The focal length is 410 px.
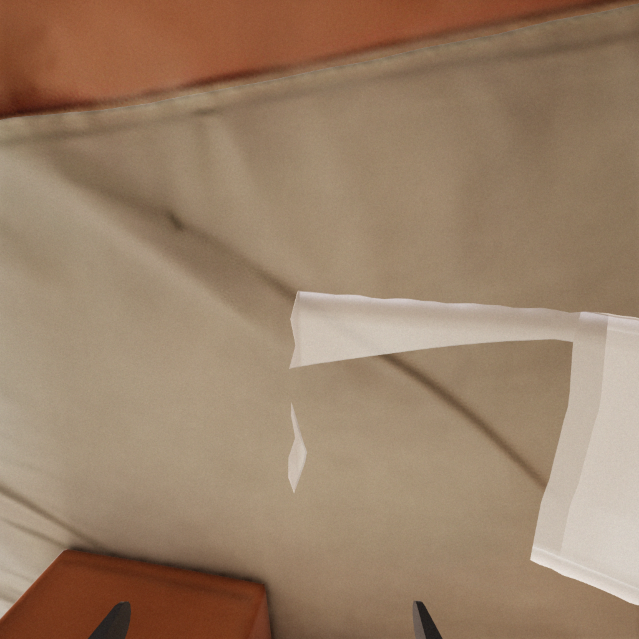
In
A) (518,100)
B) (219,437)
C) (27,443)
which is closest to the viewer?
(518,100)

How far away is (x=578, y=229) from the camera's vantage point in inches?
4.60

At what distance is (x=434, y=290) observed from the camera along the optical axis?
0.13 metres

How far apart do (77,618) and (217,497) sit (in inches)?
3.19

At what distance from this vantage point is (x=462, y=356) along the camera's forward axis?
137 mm

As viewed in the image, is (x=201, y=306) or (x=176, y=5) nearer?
(x=176, y=5)

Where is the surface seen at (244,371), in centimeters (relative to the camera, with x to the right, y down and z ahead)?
(-2.9, 2.0, 15.8)

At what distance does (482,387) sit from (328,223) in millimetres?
75

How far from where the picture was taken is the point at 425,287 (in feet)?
0.43

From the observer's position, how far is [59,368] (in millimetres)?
178

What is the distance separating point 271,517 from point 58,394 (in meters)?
0.11

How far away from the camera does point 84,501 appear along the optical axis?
0.20 meters

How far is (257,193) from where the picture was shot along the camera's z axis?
133 millimetres

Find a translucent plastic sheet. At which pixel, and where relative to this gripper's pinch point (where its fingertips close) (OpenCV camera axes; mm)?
(586, 463), offset (100, -17, 41)

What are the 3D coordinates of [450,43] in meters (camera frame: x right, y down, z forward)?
(0.035, -0.073, 0.109)

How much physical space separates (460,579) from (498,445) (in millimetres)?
67

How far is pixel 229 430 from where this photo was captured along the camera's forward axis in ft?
0.56

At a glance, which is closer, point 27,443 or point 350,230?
point 350,230
